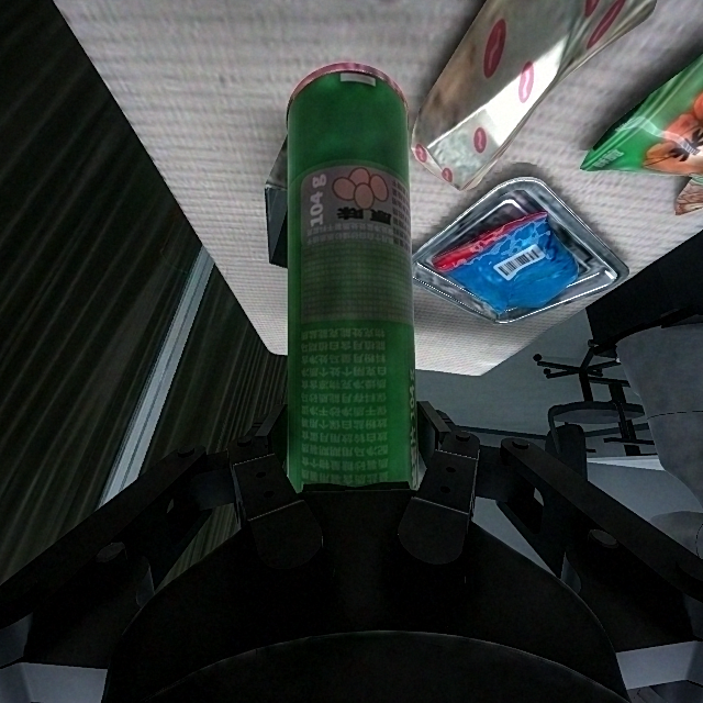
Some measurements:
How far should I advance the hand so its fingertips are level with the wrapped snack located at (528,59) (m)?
0.069 m

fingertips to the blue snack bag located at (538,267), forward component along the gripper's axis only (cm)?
21.6 cm

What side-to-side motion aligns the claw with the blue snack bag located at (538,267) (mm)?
233 mm right

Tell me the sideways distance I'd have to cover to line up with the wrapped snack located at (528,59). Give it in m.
0.113 m right

